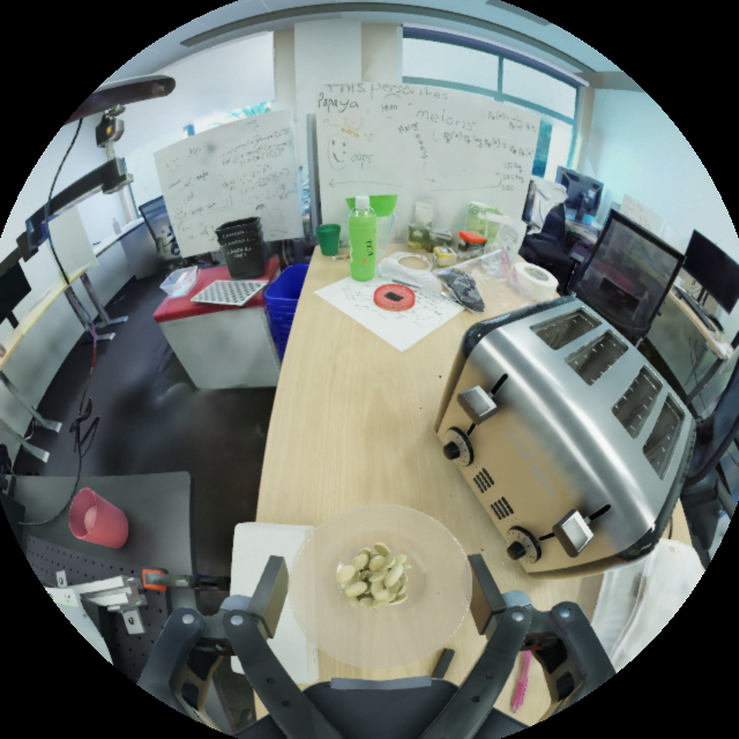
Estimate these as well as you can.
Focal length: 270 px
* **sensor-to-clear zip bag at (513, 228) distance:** 577 mm.
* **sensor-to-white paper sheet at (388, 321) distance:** 531 mm.
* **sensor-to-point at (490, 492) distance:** 258 mm.
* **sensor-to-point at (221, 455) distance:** 1086 mm.
